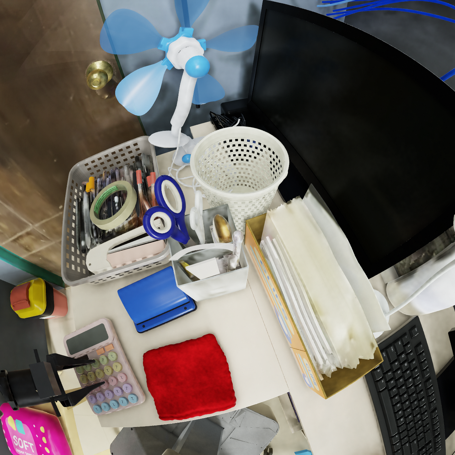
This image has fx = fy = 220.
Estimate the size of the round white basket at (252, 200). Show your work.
Physical span ≈ 14.2 cm
Edge pixels: (209, 204), (269, 133)
Span in pixels = √((269 − 209)² + (204 − 133)²) = 93 px
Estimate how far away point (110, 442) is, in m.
0.68
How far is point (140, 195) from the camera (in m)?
0.38
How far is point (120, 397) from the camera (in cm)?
26.4
